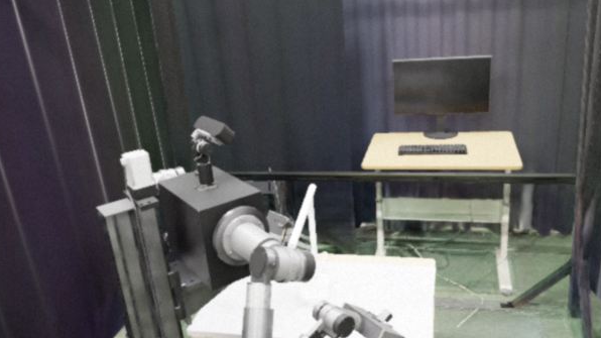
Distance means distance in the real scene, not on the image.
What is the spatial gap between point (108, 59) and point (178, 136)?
0.61 m

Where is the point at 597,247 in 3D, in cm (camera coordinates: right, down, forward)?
(135.2, 35.8, 249.9)

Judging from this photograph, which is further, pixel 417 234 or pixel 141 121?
pixel 417 234

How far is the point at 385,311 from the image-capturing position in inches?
56.21

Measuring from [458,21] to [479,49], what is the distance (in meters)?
0.21

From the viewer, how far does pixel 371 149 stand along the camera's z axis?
3.10 metres

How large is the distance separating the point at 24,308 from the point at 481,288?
2.27 meters

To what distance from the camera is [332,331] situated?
48.60 inches

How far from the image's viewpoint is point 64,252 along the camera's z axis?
2094 mm

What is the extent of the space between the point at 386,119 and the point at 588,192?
134.7cm

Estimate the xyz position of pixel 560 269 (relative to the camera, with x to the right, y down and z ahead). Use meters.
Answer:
(1.264, 0.491, 2.668)

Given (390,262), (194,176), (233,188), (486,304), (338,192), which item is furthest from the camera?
(338,192)

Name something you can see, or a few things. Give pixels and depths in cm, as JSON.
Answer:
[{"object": "white desk lamp", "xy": [314, 292], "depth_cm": 191.7}]

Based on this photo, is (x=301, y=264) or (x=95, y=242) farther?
(x=95, y=242)

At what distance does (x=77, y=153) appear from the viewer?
2.17m

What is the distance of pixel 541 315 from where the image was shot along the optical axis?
2748mm

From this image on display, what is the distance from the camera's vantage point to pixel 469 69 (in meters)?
3.06

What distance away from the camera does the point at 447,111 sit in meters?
3.17
